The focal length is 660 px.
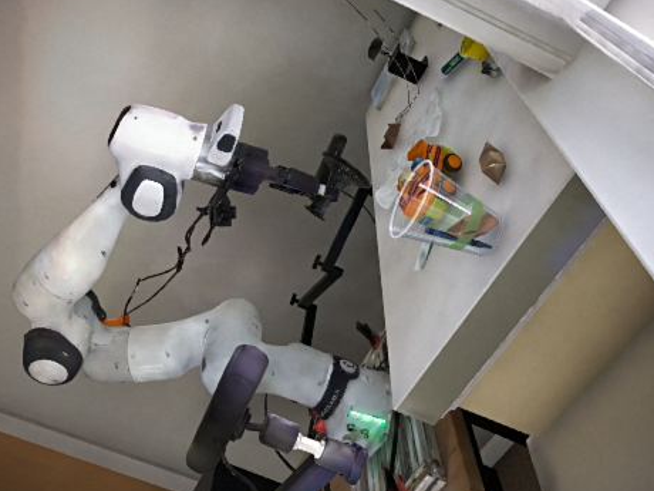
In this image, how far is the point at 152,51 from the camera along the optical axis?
1756 mm

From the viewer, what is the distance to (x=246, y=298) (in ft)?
7.10

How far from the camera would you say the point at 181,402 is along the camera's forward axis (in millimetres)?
2411

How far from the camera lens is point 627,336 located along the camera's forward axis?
2.682ft

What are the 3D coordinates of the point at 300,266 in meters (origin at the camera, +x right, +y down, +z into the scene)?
(-0.085, 0.068, 2.099)

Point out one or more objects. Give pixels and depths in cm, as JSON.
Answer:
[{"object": "clear plastic cup", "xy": [434, 208], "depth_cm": 73.4}, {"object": "black clamp", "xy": [376, 49], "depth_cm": 137.9}, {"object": "black pierced candlestick", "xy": [334, 175], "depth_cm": 104.7}]

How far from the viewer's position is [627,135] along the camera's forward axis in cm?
47.7

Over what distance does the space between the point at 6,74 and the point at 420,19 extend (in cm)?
113.7

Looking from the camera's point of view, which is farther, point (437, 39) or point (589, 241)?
point (437, 39)

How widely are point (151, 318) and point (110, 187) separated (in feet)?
3.83

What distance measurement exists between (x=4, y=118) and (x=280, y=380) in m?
1.22

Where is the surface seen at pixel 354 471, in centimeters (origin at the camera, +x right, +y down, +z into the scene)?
(2.4, 19.8, 57.7)

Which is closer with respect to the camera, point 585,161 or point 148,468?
point 585,161

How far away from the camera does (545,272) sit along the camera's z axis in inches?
29.25

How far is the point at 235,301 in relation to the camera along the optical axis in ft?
4.40

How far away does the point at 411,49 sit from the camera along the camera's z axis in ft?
5.17

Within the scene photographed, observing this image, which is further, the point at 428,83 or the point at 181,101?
the point at 181,101

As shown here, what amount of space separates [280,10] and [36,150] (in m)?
0.83
